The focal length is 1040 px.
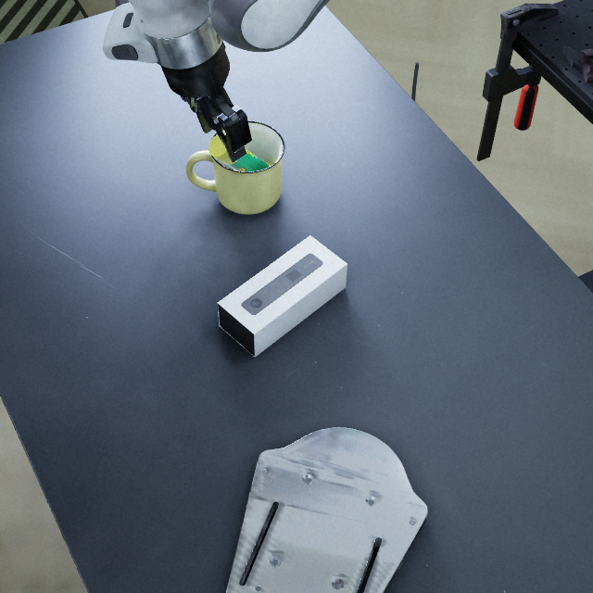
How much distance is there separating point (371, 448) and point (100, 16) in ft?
2.868

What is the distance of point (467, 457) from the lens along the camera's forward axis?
1.136 meters

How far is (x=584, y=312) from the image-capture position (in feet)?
4.149

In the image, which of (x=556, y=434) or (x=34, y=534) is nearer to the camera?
(x=556, y=434)

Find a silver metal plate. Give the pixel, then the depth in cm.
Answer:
[359,483], 109.2 cm

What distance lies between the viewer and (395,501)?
1.079 m

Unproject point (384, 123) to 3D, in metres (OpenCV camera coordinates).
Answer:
(0.125, -0.246, 1.473)

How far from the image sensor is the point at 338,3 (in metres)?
2.868

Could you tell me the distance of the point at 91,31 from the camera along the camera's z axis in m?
1.594

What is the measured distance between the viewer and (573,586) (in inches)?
41.15

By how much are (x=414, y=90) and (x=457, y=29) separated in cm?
29.9

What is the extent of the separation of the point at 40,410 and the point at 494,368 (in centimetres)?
52.4

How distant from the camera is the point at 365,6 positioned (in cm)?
285.9

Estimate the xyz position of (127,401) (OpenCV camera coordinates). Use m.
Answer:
(-0.192, 0.119, 1.175)

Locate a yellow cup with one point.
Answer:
[261,198]

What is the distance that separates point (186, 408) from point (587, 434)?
1.479ft

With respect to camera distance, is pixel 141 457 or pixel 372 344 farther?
pixel 372 344

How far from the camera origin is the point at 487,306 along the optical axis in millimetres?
1269

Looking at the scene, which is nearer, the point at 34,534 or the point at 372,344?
the point at 372,344
